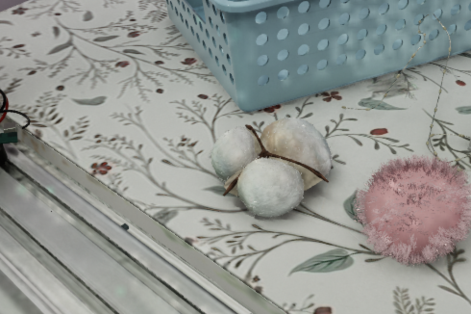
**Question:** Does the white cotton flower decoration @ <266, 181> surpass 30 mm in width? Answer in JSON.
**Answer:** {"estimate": true}

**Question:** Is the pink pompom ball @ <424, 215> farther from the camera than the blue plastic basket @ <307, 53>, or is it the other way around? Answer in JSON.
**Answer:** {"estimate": "blue plastic basket"}

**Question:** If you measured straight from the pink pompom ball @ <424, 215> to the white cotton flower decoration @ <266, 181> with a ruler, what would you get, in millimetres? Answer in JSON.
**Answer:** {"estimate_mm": 83}

